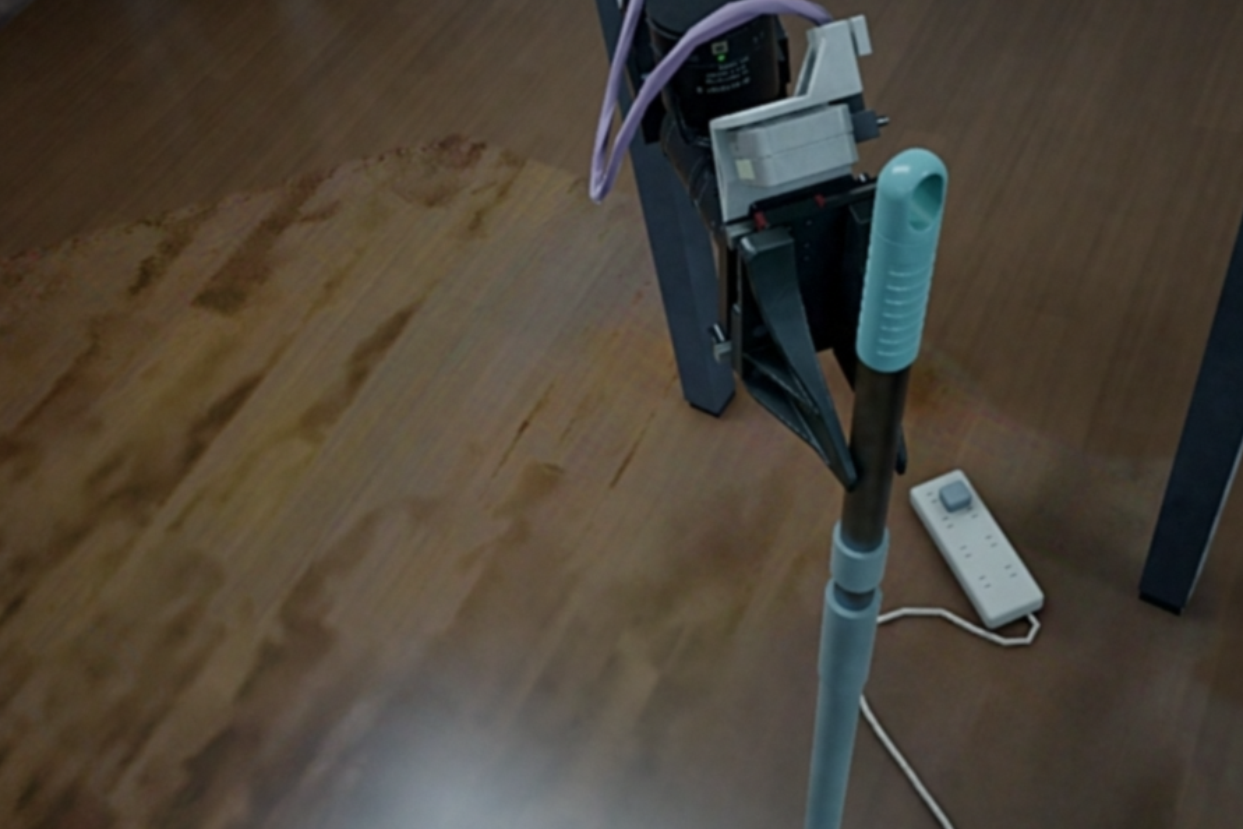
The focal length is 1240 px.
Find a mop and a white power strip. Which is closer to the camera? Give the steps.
Mop: pixel (890, 363), depth ≈ 48.8 cm
White power strip: pixel (949, 497), depth ≈ 150.8 cm
Depths: 48.8 < 150.8
Closer to the camera: mop
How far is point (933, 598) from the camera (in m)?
1.490
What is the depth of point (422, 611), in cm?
160.0
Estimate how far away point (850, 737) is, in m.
0.782
